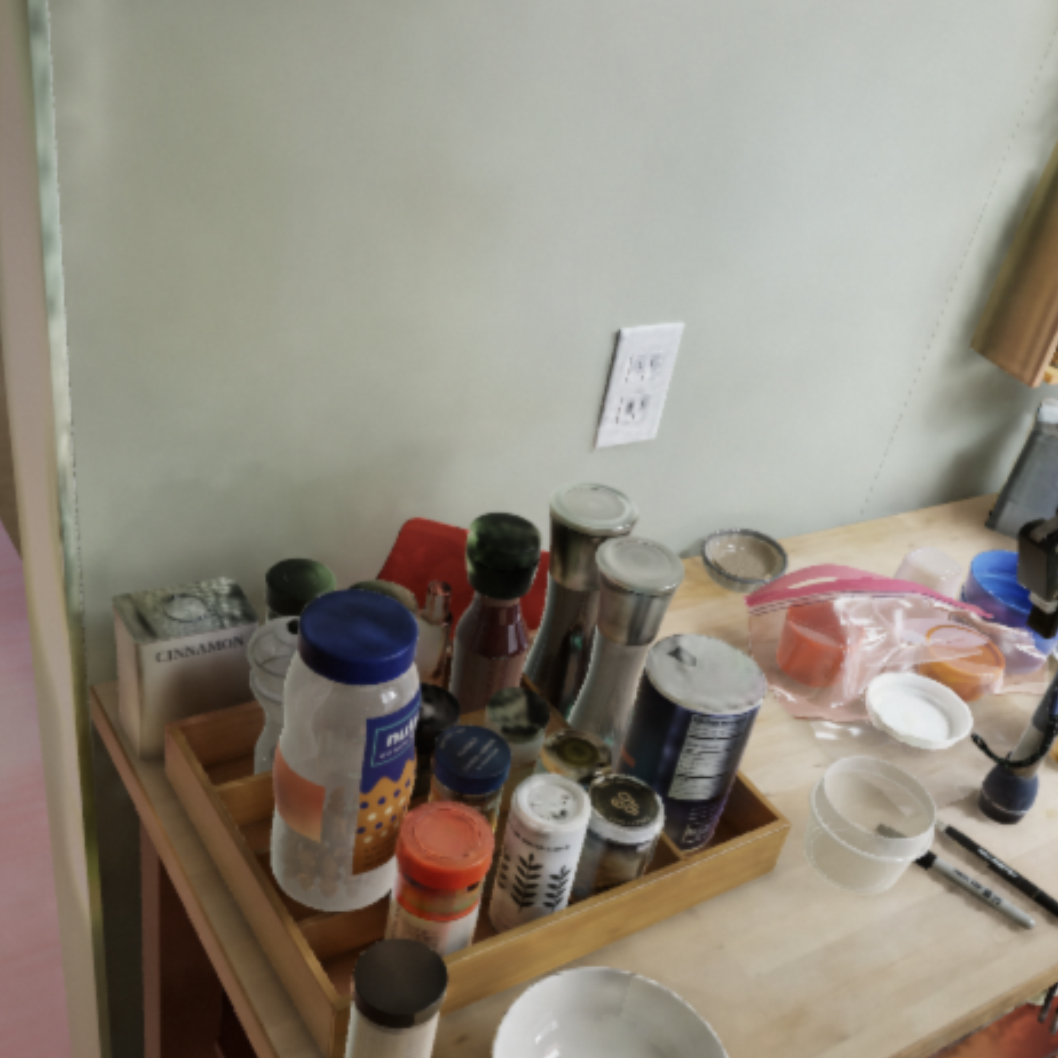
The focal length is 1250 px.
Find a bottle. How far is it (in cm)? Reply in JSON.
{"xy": [333, 823], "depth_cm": 71.0}
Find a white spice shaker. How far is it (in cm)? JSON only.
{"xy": [525, 885], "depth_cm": 78.8}
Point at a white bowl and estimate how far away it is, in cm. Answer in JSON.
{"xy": [571, 1045], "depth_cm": 76.7}
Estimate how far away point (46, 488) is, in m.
0.85
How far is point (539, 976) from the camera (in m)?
0.82
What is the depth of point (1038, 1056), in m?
1.37
